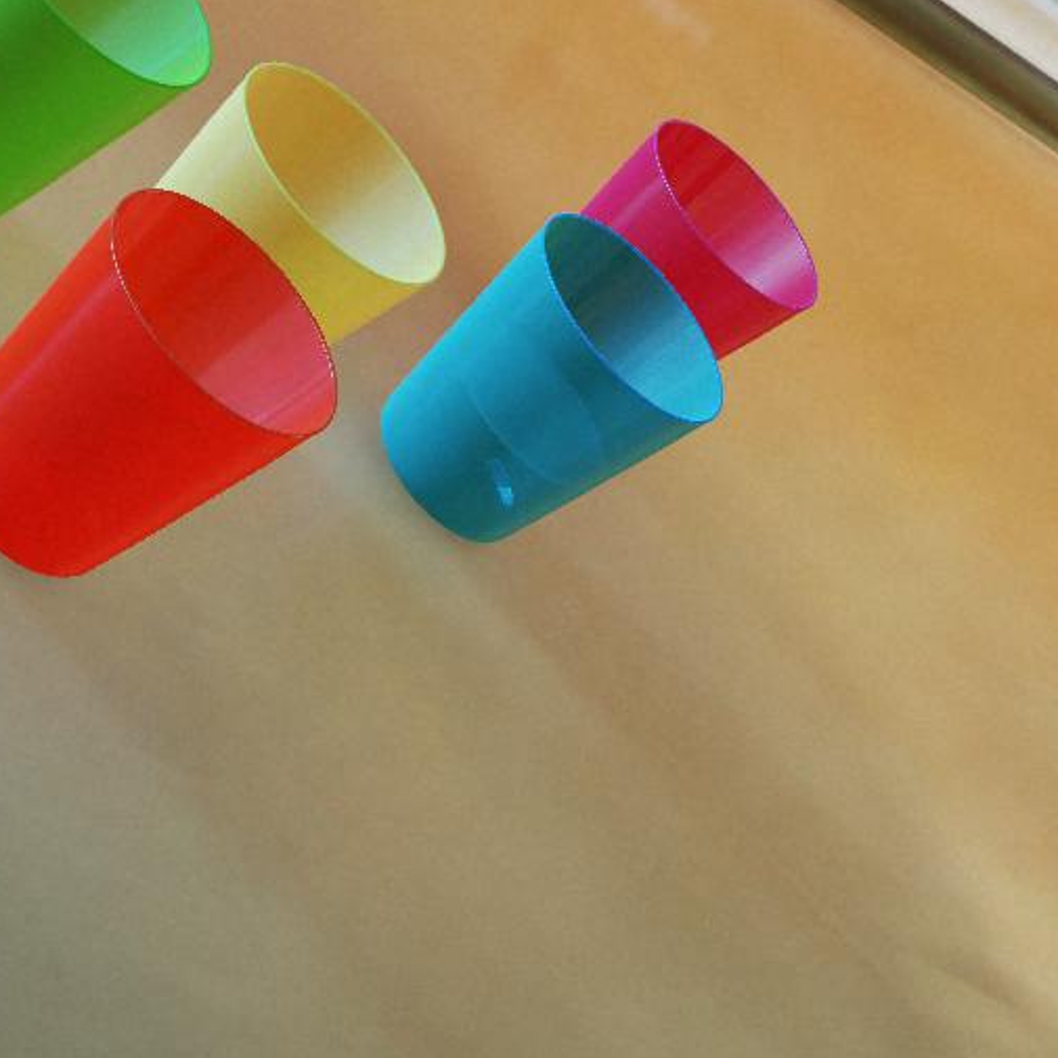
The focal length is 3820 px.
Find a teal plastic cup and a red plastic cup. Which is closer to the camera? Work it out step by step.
Teal plastic cup: pixel (547, 355), depth ≈ 112.1 cm
Red plastic cup: pixel (74, 430), depth ≈ 95.6 cm
Compare the depths: 95.6 < 112.1
Answer: red plastic cup
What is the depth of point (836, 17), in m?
1.725
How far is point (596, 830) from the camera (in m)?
1.125
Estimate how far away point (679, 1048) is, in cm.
108.4
